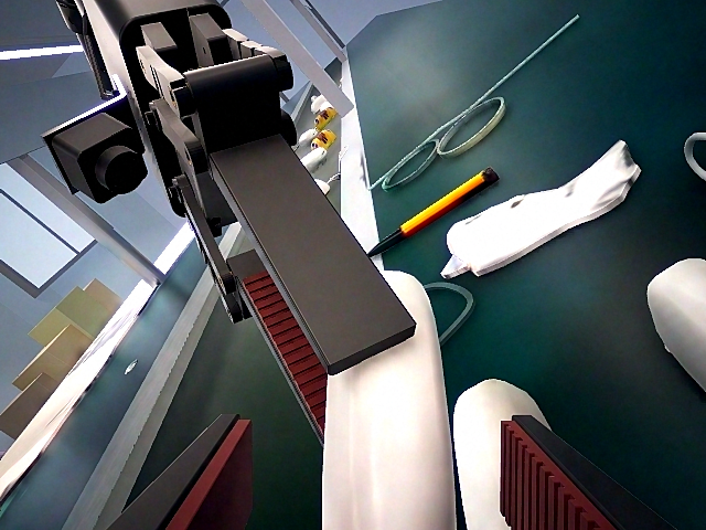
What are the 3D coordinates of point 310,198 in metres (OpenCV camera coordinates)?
(-0.012, -0.018, 0.138)

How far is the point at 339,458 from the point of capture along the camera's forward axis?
111 mm

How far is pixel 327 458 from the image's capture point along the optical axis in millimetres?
124

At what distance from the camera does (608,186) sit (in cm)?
28.0

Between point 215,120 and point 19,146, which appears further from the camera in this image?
point 19,146

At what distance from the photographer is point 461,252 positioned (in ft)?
1.111

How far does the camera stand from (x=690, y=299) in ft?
0.486

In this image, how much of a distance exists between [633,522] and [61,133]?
20.3 centimetres

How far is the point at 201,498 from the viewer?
0.080 m

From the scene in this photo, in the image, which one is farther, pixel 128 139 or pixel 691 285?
pixel 128 139

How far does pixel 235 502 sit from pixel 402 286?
6.5 centimetres

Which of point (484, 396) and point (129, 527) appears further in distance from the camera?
point (484, 396)

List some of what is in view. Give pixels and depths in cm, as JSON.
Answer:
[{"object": "grey ring", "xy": [485, 105], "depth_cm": 53.5}, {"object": "crumpled white cloth", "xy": [517, 218], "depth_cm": 32.1}]

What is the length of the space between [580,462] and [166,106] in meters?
0.162

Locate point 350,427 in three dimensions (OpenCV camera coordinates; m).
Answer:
(-0.001, 0.035, 0.111)

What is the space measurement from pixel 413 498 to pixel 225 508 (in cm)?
3.6

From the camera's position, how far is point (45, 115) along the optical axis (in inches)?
60.40

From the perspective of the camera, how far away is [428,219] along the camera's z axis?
42.2 cm
